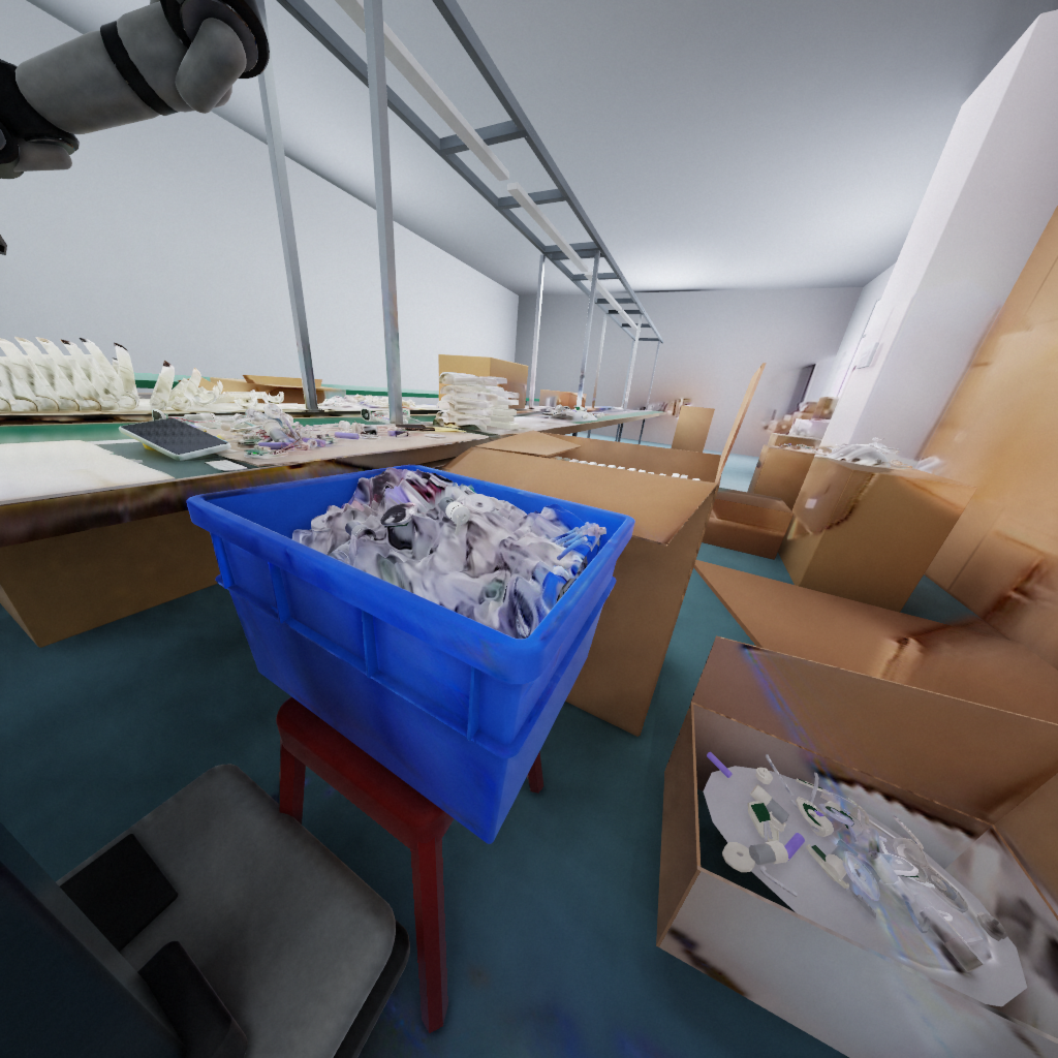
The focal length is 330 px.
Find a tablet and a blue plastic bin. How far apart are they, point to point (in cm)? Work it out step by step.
Tablet: pixel (173, 439), depth ~ 54.7 cm
Blue plastic bin: pixel (390, 676), depth ~ 35.2 cm
Offset in the image plane ~ 53.3 cm
Depth offset = 54.7 - 35.2 = 19.5 cm
Straight-line distance = sqrt(offset in the image plane**2 + depth offset**2) = sqrt(53.3**2 + 19.5**2) = 56.8 cm
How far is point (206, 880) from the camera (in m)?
0.488
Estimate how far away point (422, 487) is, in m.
0.606
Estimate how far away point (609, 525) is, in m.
0.591
